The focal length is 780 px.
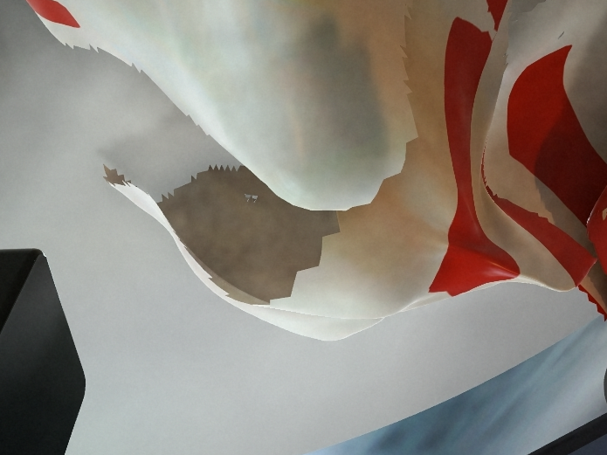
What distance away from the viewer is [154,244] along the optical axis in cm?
35.7

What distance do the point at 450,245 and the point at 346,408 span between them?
0.288m

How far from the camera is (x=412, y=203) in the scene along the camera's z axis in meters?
0.218

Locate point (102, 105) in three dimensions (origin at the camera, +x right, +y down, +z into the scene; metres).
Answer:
(-0.077, -0.047, 0.309)

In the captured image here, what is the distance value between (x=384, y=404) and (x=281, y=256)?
0.696ft

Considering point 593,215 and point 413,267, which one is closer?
point 413,267

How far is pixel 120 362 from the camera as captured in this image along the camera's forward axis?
39.0cm

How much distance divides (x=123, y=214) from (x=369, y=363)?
201 millimetres

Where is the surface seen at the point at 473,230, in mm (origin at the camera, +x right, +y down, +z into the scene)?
(52, 1, 237)

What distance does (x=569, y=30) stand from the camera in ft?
1.146

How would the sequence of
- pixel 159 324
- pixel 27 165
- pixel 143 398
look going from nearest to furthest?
pixel 27 165, pixel 159 324, pixel 143 398

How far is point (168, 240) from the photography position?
0.359 metres

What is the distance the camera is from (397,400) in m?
0.513

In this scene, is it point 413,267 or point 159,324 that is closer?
point 413,267

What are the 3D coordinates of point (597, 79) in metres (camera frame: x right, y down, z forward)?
(0.140, -0.071, 0.368)

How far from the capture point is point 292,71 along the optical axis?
6.18 inches

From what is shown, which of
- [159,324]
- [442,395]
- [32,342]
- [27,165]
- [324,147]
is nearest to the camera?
[32,342]

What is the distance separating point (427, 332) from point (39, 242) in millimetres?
248

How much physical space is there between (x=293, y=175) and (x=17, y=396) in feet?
0.328

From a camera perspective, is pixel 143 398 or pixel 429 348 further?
pixel 429 348

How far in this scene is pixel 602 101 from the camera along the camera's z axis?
36.9cm

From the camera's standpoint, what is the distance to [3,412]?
0.068 metres

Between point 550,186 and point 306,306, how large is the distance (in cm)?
20.0
